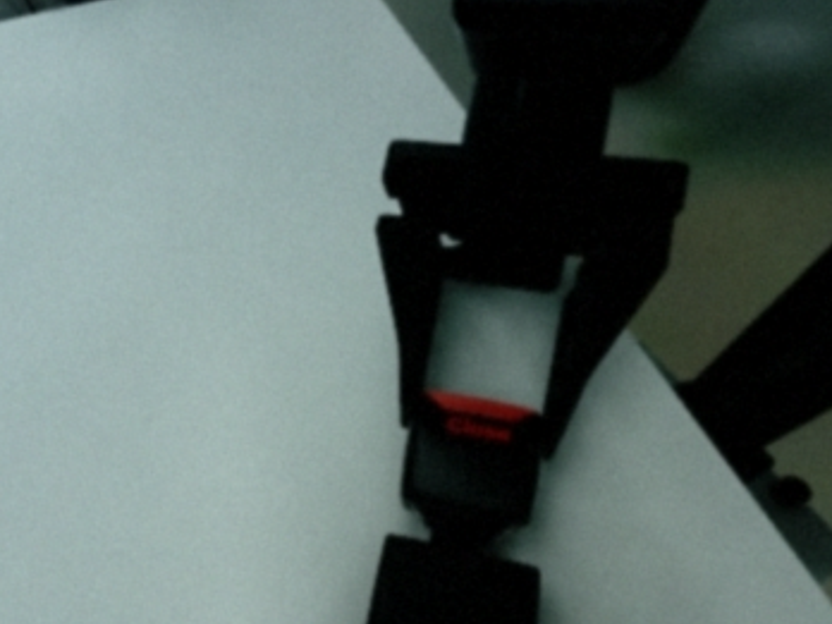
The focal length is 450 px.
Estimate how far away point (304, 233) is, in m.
0.267
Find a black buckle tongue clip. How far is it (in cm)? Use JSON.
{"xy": [457, 479], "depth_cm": 15.4}
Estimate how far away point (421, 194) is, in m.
0.186
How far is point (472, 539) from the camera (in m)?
0.155
